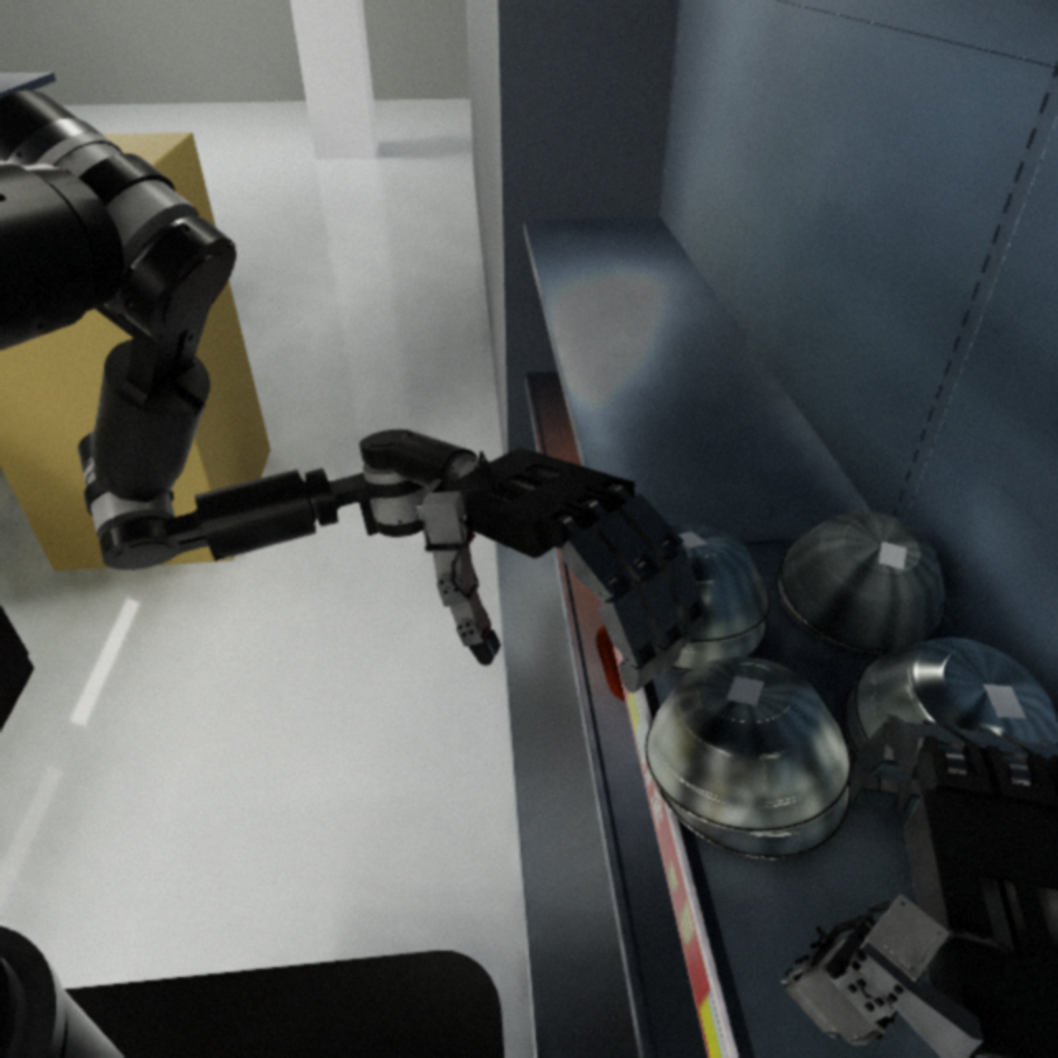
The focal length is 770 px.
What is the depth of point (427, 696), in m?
1.827
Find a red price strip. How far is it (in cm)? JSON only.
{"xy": [713, 1020], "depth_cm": 49.3}
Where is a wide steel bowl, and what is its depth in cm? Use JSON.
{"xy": [718, 754], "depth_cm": 55.8}
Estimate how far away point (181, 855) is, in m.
1.517
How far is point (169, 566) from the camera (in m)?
2.199
